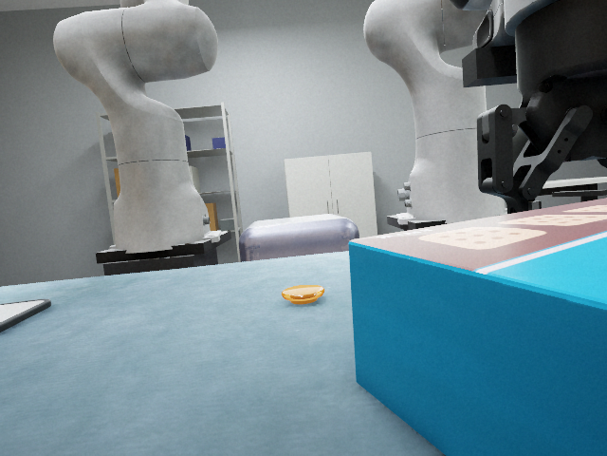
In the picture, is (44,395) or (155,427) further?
(44,395)

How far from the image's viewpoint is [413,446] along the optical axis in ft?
0.330

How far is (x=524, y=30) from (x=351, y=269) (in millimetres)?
238

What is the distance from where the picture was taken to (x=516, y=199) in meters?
0.256

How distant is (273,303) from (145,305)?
10.5cm

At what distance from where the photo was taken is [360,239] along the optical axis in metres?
0.128

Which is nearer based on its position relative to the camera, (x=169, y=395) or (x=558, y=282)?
(x=558, y=282)

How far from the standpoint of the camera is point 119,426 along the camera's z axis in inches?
4.86

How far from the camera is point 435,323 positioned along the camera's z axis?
0.093 meters

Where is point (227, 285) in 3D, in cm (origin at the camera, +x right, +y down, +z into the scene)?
(-6.7, 5.1, 32.2)

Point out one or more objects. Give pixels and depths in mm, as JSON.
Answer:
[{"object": "whiteboard", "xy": [15, 311], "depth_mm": 278}, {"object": "orange disc", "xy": [306, 296], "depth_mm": 236}]

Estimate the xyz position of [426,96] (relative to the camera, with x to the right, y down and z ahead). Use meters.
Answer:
(0.192, -0.206, 0.570)

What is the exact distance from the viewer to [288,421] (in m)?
0.117

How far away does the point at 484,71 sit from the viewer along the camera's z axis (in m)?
0.306

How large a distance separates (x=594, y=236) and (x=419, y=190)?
51.2 centimetres

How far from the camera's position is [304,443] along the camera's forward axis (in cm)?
10.6

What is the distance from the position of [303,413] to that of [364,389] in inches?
0.97

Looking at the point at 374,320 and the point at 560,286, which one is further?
the point at 374,320
